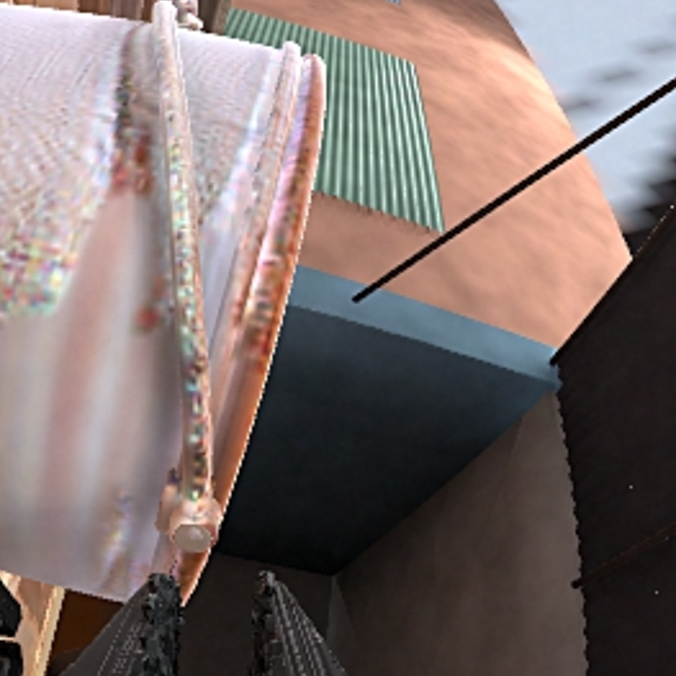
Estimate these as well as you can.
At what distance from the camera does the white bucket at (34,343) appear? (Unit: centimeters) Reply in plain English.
The white bucket at (34,343) has a depth from the camera of 9.8 centimeters.
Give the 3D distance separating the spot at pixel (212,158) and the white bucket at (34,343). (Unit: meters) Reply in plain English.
The white bucket at (34,343) lies at a distance from the spot at pixel (212,158) of about 0.047 meters.
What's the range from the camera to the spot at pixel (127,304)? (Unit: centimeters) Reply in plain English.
The depth of the spot at pixel (127,304) is 10.2 centimeters.
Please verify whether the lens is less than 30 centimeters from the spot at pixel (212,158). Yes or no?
Yes.
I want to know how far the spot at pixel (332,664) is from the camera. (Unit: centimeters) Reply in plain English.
The z-distance from the camera to the spot at pixel (332,664) is 6.3 centimeters.
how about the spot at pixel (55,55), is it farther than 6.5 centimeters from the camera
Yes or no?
Yes.
